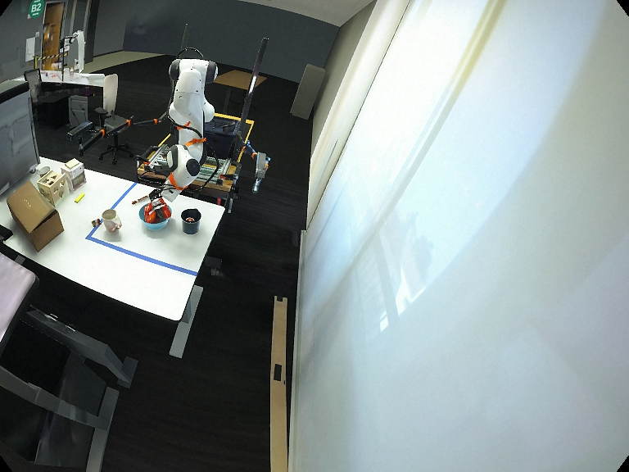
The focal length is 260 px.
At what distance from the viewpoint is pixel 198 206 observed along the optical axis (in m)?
1.390

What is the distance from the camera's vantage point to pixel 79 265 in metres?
0.845

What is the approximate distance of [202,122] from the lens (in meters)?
0.968

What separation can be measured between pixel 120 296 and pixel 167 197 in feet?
1.491

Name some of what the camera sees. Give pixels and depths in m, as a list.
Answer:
- cardboard box [33,206]: 0.761 m
- dark cup [185,214]: 1.216 m
- beige mug [106,216]: 1.013 m
- wooden shape sorter box [62,192]: 0.998 m

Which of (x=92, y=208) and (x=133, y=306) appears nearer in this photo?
(x=133, y=306)

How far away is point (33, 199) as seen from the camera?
78.0 centimetres

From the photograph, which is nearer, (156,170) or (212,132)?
(156,170)

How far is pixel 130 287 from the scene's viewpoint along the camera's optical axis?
904 millimetres

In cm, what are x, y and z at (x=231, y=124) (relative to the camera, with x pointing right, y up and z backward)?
(-54.9, 73.4, -158.2)

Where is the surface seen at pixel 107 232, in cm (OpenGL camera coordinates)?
(-102.4, 1.8, -102.9)

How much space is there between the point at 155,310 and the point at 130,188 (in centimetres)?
84.5

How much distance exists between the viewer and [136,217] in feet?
3.822

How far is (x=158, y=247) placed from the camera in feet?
3.612

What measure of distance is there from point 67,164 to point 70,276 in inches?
28.81

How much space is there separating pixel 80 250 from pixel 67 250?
7.8 cm

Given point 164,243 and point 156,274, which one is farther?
point 164,243

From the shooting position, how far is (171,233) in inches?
46.67
